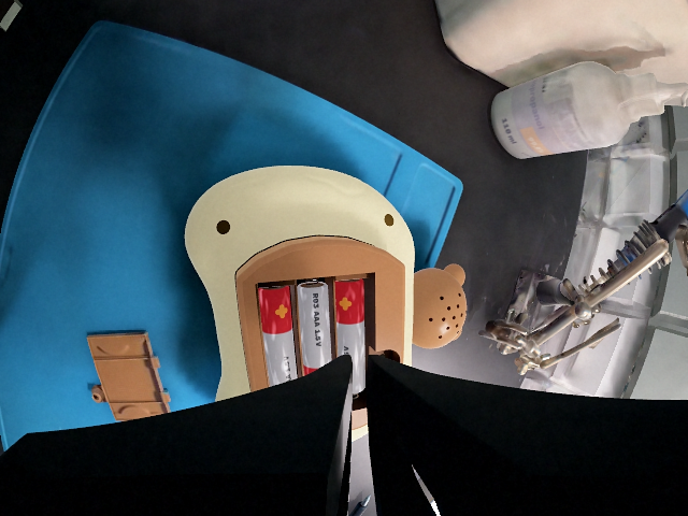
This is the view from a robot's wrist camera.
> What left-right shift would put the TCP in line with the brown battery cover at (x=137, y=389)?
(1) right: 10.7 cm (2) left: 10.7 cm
(2) left: 10.7 cm
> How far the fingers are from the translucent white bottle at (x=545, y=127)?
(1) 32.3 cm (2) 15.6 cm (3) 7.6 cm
(2) 15.6 cm
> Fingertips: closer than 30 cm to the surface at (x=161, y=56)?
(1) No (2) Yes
(2) Yes
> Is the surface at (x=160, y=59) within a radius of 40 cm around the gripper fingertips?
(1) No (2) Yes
(2) Yes
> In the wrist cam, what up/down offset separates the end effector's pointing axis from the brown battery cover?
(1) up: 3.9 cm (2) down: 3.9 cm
(2) down: 3.9 cm
